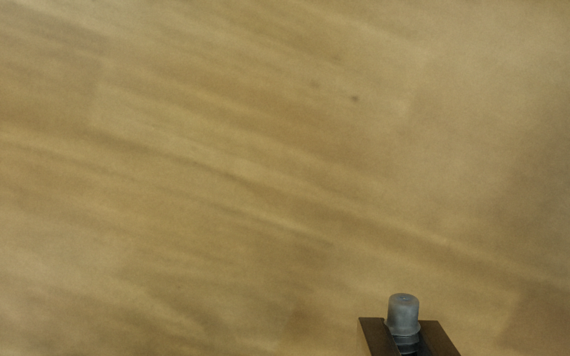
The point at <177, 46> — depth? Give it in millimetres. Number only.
181
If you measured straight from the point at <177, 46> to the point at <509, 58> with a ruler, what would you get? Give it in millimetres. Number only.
93
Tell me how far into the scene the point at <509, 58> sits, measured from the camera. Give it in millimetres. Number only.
184
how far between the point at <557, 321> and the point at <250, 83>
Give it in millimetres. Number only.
127
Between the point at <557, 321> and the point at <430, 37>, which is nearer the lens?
point at <430, 37>
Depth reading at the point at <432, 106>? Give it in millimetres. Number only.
188
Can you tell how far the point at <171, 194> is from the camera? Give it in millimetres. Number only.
196
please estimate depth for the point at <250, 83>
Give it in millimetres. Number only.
185
